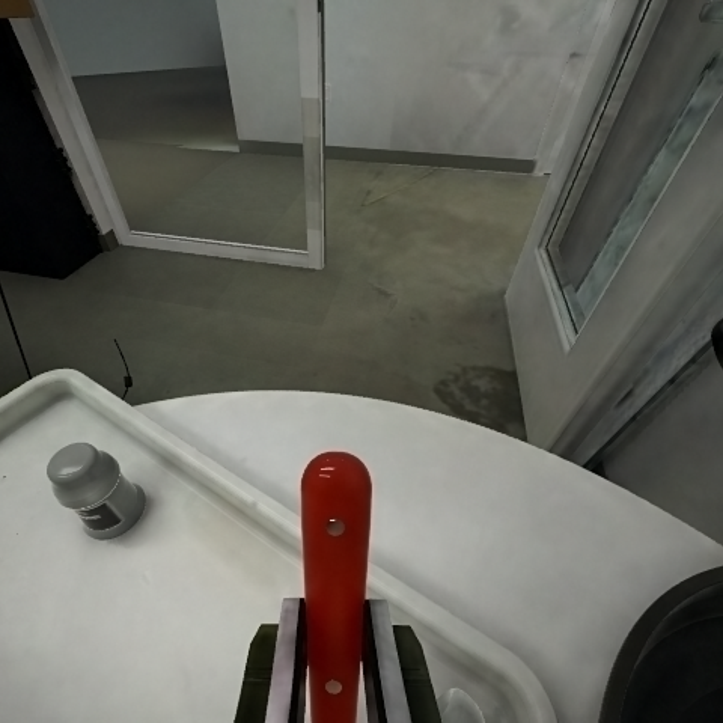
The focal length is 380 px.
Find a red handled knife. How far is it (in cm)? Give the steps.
Position in the image: (345, 488)
Endpoints: (304, 587), (366, 587)
Size in the image = 366 - 304 = 62 px
Actual size ≈ 1.6 cm
Depth = focal length × actual size / size in the image = 380 × 1.6 / 62 = 9.8 cm
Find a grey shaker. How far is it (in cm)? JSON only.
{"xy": [76, 475], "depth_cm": 22.7}
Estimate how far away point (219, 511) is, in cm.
28.2
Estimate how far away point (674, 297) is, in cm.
66.2
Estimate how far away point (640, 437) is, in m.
0.878
